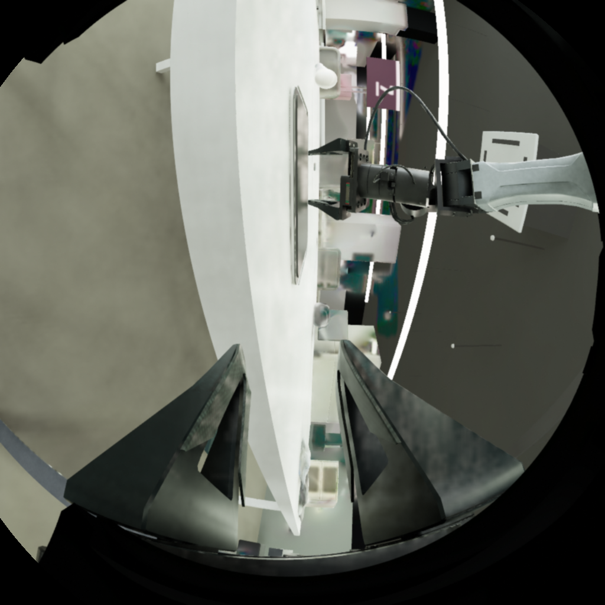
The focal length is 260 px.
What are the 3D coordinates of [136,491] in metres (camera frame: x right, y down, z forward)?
(-0.029, 0.032, 0.029)

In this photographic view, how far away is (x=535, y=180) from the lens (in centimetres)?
18.2

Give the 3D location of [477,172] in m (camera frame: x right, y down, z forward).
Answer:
(0.230, -0.170, 0.250)

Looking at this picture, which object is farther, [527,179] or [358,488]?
[527,179]

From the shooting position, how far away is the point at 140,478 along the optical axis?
0.104ft

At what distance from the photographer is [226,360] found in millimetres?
85

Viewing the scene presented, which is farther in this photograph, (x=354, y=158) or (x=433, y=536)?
(x=354, y=158)

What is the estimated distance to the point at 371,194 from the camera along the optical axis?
1.158 feet

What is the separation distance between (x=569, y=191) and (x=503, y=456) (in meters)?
0.31

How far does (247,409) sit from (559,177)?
35.7 cm

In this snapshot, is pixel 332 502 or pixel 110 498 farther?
pixel 332 502

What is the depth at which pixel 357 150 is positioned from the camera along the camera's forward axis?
31.9 centimetres

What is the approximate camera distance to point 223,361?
8.3cm

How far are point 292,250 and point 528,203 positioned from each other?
1.037 feet

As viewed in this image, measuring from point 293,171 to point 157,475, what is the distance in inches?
10.12

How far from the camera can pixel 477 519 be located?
0.009m

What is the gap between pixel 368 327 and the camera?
163.4 centimetres

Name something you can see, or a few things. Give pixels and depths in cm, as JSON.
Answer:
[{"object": "thin rectangular slab", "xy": [299, 150], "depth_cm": 24.3}, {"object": "white light bulb", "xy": [325, 74], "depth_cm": 50.8}]
